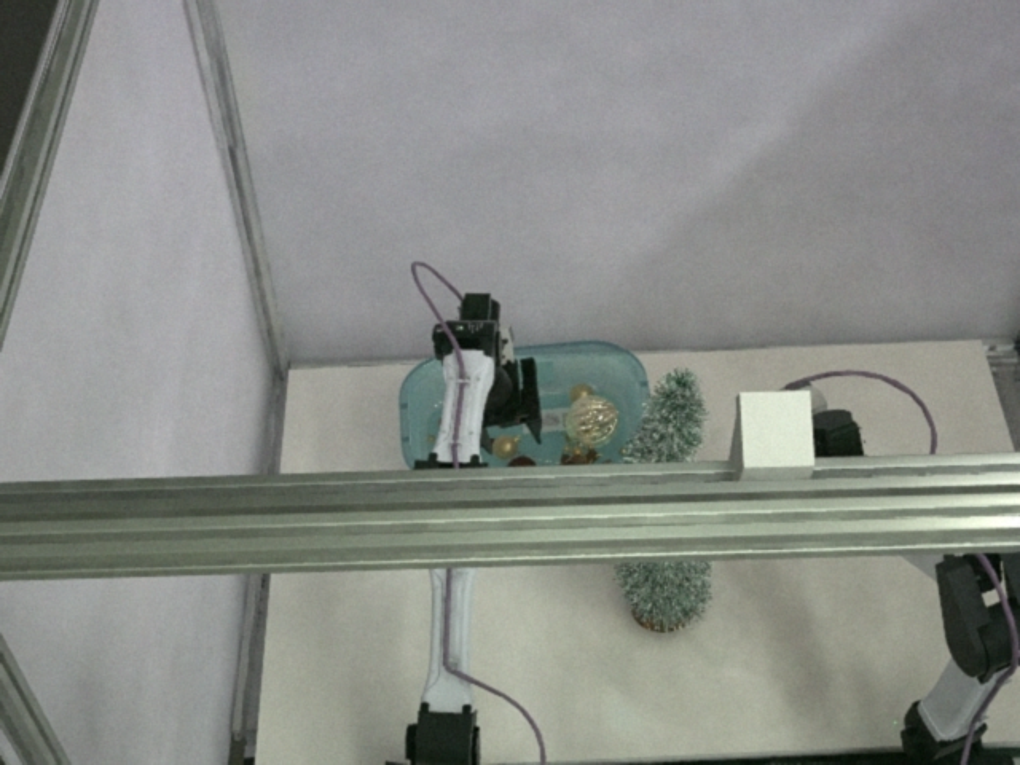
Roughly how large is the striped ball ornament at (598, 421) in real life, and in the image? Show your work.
Physical span ≈ 7.7 cm
Edges: (566, 421), (617, 421)
Span in the image = 617 - 566 = 51 px
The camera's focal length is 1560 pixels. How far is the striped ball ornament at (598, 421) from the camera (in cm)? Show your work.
Distance = focal length × physical span / span in the image = 1560 × 7.7 / 51 = 235.5 cm
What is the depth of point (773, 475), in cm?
110.8
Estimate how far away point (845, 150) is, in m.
2.216
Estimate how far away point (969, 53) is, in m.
2.091
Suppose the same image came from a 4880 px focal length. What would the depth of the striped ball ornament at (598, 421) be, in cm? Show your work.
Distance = focal length × physical span / span in the image = 4880 × 7.7 / 51 = 736.8 cm
